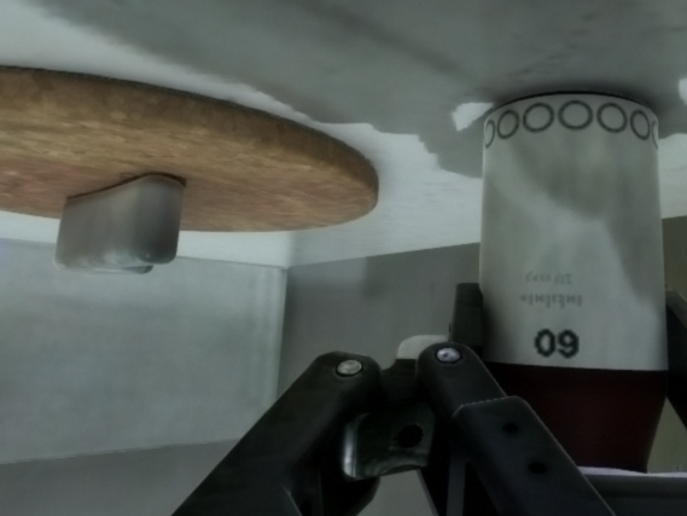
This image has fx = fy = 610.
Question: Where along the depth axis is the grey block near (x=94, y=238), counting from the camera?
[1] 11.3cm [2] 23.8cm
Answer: [2] 23.8cm

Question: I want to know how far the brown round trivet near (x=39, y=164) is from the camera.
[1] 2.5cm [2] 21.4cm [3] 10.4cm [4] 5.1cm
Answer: [2] 21.4cm

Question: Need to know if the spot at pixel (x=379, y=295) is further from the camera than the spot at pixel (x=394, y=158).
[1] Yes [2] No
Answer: [1] Yes

